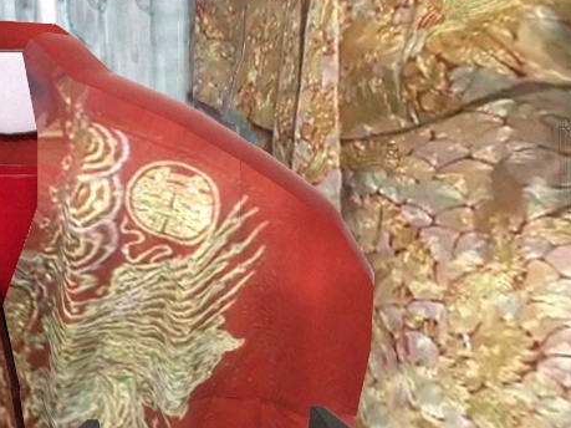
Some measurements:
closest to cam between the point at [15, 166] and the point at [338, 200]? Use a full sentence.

Of the point at [338, 200] and the point at [15, 166], the one nearer the lens is the point at [15, 166].

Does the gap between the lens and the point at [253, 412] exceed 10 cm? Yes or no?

Yes.

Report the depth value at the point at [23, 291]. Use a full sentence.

The scene depth at the point at [23, 291] is 23.0 cm.

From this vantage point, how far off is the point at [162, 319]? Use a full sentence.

The point at [162, 319] lies at roughly 23.9 cm from the camera.

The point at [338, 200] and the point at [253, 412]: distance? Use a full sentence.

From the point at [338, 200] to the point at [253, 412] it is 17.6 cm.

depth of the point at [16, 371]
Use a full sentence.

The range from the camera to the point at [16, 371] is 25.0 cm.

